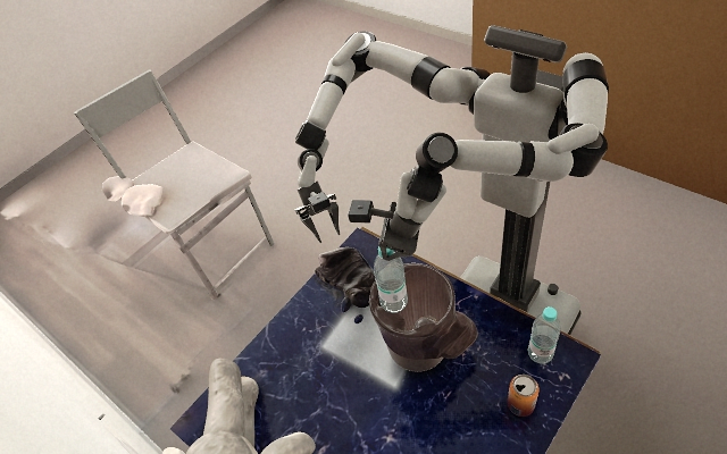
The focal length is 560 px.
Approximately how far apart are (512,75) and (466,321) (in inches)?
23.52

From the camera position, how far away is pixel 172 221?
7.526ft

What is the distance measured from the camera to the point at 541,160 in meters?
0.990

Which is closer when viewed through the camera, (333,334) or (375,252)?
(333,334)

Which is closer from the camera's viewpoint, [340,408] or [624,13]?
[340,408]

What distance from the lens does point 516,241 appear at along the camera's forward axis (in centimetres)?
187.8

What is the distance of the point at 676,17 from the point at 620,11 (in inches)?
8.49

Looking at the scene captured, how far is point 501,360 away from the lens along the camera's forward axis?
1467 mm

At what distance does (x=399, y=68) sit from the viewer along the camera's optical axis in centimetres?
137.8

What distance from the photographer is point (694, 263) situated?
96.27 inches

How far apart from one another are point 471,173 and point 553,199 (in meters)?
0.441

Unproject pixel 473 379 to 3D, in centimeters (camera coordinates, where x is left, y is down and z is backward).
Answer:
(-28.4, 39.5, -144.4)

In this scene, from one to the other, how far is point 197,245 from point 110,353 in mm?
662

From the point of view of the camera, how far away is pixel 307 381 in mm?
1501

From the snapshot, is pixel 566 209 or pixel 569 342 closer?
pixel 569 342

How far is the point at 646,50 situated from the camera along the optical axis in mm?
2367

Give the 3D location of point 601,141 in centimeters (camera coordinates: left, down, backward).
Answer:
(-43.9, -15.8, -102.9)
